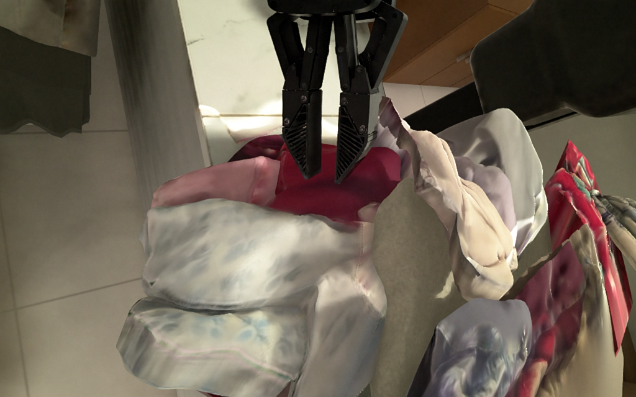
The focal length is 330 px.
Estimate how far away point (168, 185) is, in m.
0.333
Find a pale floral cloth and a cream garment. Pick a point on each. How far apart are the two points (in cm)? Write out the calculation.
Pale floral cloth: at (212, 315), depth ≈ 24.2 cm
Cream garment: at (474, 255), depth ≈ 22.6 cm
Gap in the image plane ≈ 19.0 cm
Depth gap = 24.2 − 22.6 = 1.6 cm
Total distance = √(gap in the image plane² + depth gap²) = √(19.0² + 1.6²) = 19.1 cm
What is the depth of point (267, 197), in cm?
33.0
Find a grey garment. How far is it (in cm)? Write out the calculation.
Location: (482, 139)
Edge pixels: (471, 117), (541, 226)
Apparent size = √((541 − 471)² + (226 − 117)²) = 130 px
Physical size ≈ 11.2 cm
Depth = focal length × physical size / apparent size = 330 × 11.2 / 130 = 28.4 cm
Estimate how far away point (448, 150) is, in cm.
25.7
